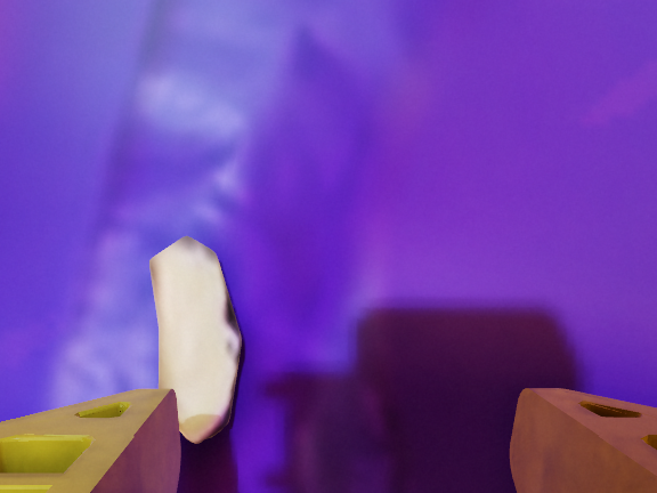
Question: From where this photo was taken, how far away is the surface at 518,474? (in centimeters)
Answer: 10

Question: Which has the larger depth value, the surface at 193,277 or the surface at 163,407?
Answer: surface at 193,277

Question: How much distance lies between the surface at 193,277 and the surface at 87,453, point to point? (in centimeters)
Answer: 6

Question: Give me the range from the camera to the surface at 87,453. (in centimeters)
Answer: 7

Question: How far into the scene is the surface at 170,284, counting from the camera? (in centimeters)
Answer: 12

